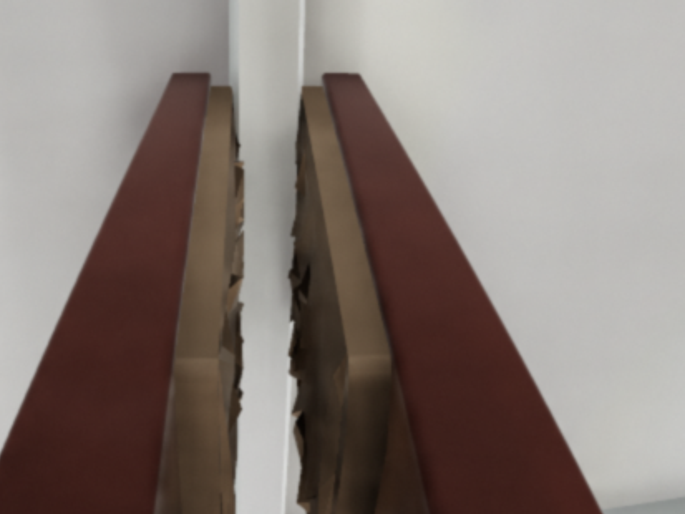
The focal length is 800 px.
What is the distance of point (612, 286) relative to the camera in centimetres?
8.5

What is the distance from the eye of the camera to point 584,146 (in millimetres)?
75

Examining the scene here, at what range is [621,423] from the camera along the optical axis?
97 millimetres

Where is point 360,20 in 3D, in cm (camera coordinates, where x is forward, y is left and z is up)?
(6.7, -0.2, 2.0)

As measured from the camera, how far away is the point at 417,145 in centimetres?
7.3

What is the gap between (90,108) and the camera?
0.07m

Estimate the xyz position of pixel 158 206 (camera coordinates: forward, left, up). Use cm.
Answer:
(4.6, 1.1, 0.3)

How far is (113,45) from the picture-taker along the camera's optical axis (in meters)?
0.07

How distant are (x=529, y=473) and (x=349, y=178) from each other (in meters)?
0.03

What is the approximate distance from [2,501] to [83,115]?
49 mm

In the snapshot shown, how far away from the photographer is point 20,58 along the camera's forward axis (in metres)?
0.07

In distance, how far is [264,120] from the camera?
61mm

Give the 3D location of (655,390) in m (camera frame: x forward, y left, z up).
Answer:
(0.094, -0.039, -0.017)

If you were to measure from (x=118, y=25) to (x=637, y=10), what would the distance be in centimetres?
4.8

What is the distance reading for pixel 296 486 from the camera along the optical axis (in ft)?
0.31
